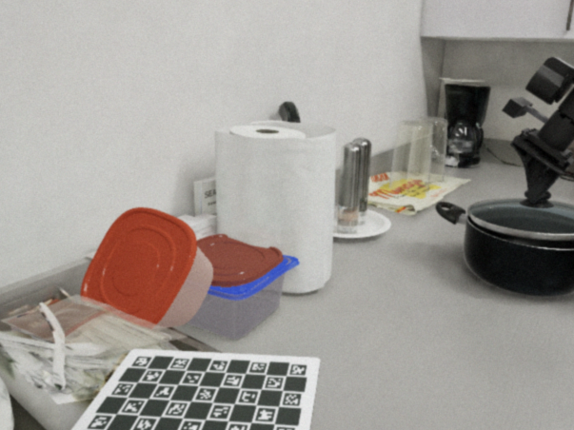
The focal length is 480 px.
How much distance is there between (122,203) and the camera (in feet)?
2.600

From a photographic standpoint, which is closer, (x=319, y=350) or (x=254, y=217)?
(x=319, y=350)

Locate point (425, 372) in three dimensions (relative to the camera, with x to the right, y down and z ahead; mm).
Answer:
(191, 217, 649)

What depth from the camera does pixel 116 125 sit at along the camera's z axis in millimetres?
753

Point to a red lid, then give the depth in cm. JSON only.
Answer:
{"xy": [240, 265], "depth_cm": 75.3}

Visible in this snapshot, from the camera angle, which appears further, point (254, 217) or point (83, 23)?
point (254, 217)

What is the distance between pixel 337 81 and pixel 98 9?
72.4 cm

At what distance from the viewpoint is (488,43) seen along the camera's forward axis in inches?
73.91

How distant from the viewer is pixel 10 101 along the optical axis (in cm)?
62.2

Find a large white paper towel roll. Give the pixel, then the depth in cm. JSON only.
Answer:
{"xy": [297, 176], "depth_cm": 77.3}

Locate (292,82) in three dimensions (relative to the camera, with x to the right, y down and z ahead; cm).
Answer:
(1.5, -31.3, 111.4)

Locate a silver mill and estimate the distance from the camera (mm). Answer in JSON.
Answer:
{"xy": [346, 220], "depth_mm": 1112}

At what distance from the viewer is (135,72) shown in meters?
0.761

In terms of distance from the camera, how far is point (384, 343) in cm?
71.2

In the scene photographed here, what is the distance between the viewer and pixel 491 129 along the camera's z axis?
1957 millimetres

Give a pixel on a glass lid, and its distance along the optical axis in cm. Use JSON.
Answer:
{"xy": [544, 214], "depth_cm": 81.8}

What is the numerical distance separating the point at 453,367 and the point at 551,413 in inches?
5.12

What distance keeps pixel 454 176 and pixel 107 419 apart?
1548mm

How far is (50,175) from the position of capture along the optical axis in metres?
0.685

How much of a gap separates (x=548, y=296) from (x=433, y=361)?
1.051 feet

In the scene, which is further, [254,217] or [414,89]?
[414,89]
